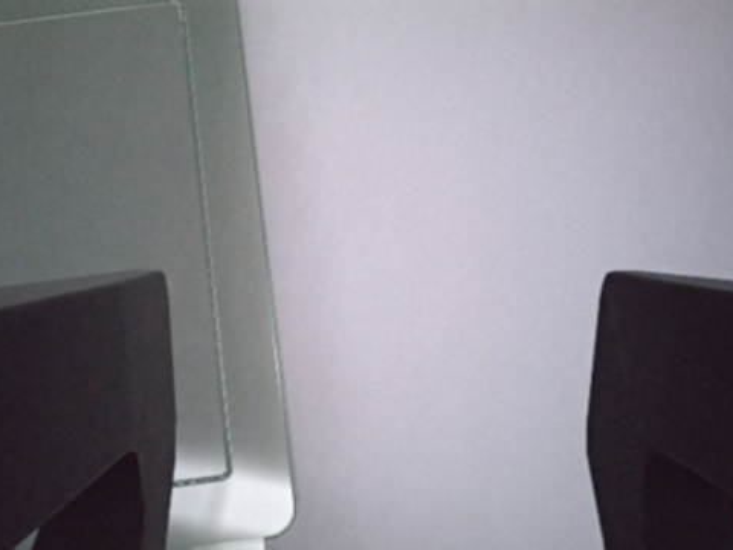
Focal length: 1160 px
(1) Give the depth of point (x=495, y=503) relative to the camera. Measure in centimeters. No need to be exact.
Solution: 25 cm
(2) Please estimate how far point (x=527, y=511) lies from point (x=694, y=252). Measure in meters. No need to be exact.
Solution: 0.07 m
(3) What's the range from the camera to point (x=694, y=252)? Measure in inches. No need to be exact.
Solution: 10 in
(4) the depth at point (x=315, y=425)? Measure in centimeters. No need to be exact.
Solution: 25 cm
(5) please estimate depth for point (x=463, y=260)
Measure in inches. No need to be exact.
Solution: 10 in
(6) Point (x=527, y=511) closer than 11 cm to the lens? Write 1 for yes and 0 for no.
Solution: 0
